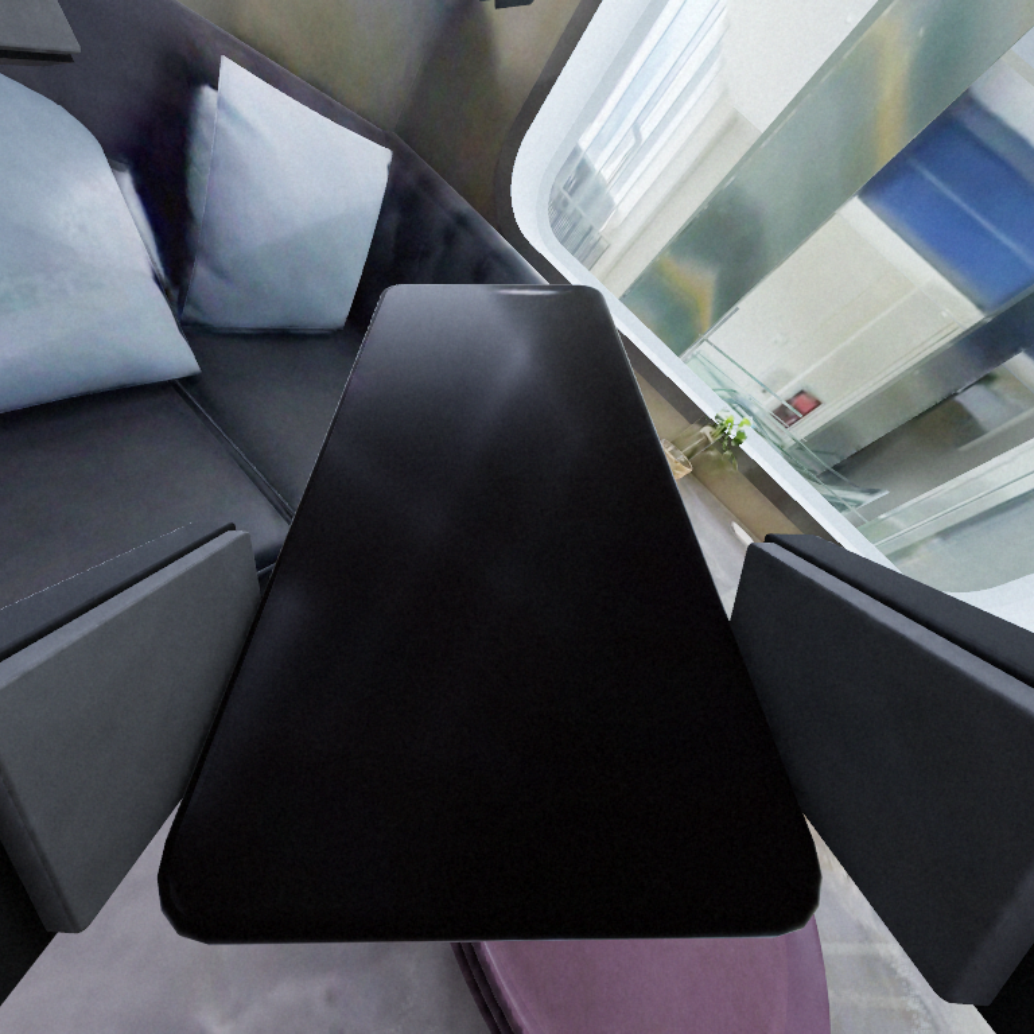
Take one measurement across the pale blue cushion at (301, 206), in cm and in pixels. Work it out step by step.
Actual span ≈ 32.7 cm
Edges: (206, 191), (378, 218)
Span in pixels = sqrt((378 - 206)^2 + (218 - 191)^2) = 174 px
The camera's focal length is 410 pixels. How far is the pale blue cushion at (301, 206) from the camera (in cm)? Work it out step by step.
Depth = focal length * actual span / span in pixels = 410 * 32.7 / 174 = 77.1 cm
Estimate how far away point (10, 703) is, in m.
0.031
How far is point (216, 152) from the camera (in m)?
0.636
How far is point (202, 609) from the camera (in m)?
0.053
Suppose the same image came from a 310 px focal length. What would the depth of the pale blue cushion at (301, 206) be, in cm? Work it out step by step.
Depth = focal length * actual span / span in pixels = 310 * 32.7 / 174 = 58.3 cm
